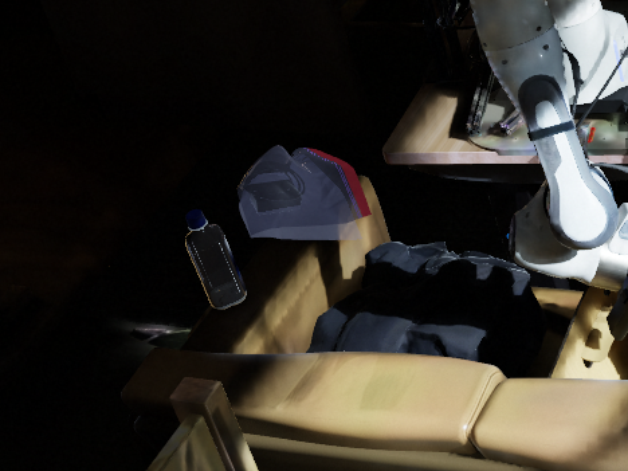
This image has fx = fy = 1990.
<question>Distance between the bottle at [224, 279] and the clear plastic packaging at [275, 189] please</question>
<answer>0.21 m</answer>
<question>Please report the distance between the lens and the spot at [617, 31].</question>
<answer>3.33 m</answer>
<question>Pick the farther one: the sofa back cushion at [301, 387] or the clear plastic packaging at [275, 189].</question>
<answer>the clear plastic packaging</answer>
<question>depth check: the bottle at [224, 279] vs the spot at [463, 214], which is farther</question>
<answer>the spot at [463, 214]</answer>
<question>Looking at this photo, what's the depth of the spot at [306, 459]?</question>
<answer>2.85 m</answer>
<question>the camera and the spot at [561, 287] less than 7 m apart?</question>
<answer>yes</answer>
